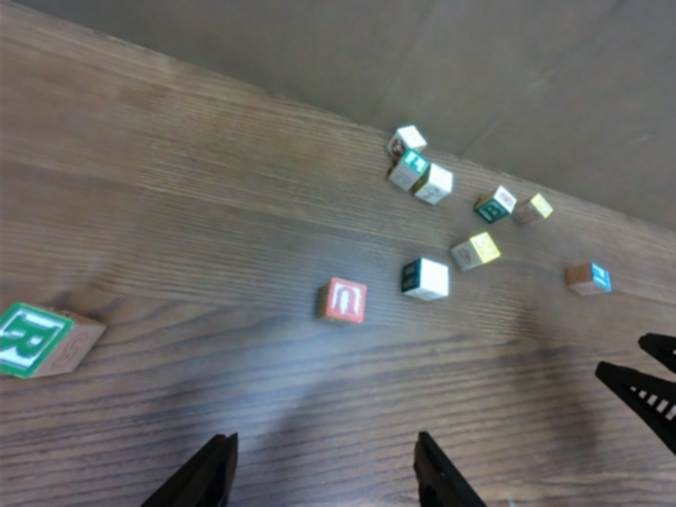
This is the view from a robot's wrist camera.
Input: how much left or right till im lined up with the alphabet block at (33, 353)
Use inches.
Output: 5.9in to the left.
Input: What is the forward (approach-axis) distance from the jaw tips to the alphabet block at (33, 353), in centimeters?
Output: 3.3cm.
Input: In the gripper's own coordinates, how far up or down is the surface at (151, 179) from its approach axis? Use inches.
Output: 4.3in up.
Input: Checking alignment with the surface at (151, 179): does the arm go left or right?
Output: Left.
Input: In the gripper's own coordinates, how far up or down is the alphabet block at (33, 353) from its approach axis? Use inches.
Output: 0.6in up.
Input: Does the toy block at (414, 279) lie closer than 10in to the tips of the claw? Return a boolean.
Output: True
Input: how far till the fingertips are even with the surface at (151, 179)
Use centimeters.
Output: 13.5cm.
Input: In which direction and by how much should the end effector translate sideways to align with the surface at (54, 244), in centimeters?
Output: 19.2cm to the left.
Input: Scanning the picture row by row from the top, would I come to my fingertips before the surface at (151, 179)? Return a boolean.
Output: False.
